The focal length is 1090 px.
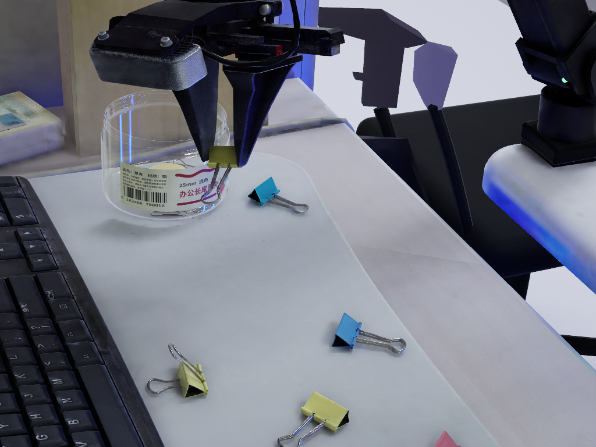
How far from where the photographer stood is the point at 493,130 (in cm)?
182.4

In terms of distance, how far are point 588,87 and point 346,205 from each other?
0.835ft

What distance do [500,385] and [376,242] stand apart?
20.7cm

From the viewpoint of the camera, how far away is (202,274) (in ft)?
2.599

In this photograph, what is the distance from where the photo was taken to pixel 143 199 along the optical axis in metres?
0.842

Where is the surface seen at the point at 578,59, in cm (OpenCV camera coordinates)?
(25.6, -15.0, 99.6)

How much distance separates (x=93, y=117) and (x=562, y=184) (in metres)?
0.455

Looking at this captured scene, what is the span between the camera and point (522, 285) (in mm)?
1849

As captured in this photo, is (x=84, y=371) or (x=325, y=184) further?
(x=325, y=184)

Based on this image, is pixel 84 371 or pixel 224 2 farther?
pixel 224 2

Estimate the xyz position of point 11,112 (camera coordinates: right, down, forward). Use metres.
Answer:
(-0.282, -0.110, 1.073)

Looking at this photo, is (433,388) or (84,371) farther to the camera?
(433,388)

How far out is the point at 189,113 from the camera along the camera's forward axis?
74.5 centimetres

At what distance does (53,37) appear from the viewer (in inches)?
44.67

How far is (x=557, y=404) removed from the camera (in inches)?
30.64

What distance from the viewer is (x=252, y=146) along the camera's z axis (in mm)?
749

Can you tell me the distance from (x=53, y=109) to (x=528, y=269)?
2.370 ft
